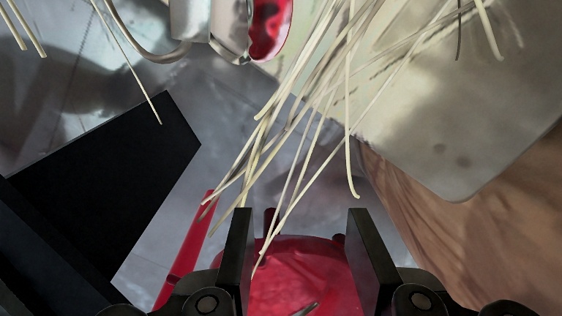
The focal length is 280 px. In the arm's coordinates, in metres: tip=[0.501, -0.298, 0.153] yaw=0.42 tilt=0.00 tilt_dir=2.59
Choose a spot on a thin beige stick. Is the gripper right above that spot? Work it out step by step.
Thin beige stick: at (16, 12)
Where the gripper would land: (294, 166)
Offset right in the image ≈ -0.129 m
Offset up in the image ≈ 0.079 m
Image right, in the arm's axes = (cos(yaw), sin(yaw)) = (cos(0.42), sin(0.42)) = (0.913, 0.408)
Image up, in the arm's axes = (-sin(yaw), cos(yaw)) = (-0.408, 0.913)
Move = offset right × image right + offset up × image up = -0.129 × (0.913, 0.408) + 0.079 × (-0.408, 0.913) = (-0.150, 0.019) m
Goal = tip + move = (0.501, -0.298) + (-0.150, 0.019) = (0.351, -0.279) m
Length of the move = √((-0.150)² + 0.019²) = 0.151 m
Lined up (within 0.02 m)? 0.151 ≥ 0.02, so no
